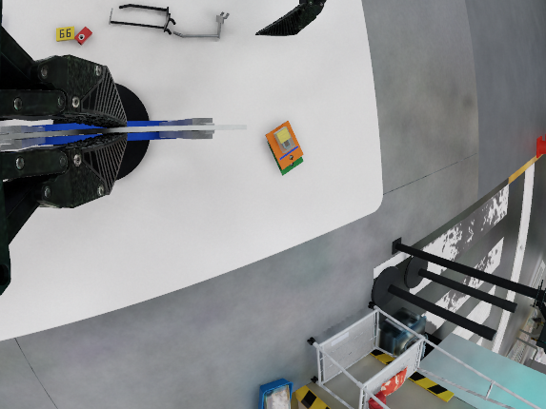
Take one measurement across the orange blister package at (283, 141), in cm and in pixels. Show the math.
Physical size ~ 7.3 cm
Opposite edges: (276, 127), (293, 162)
Size in pixels = sqrt((293 - 276)**2 + (162 - 127)**2) = 39 px
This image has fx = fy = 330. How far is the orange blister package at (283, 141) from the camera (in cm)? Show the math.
Depth = focal length * physical size / size in pixels = 330 * 7.3 / 39 = 61.8 cm
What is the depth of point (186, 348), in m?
1.431
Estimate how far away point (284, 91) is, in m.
0.591
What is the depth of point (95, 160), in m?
0.140
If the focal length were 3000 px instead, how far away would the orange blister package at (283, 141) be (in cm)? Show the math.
Depth = focal length * physical size / size in pixels = 3000 * 7.3 / 39 = 561.5 cm
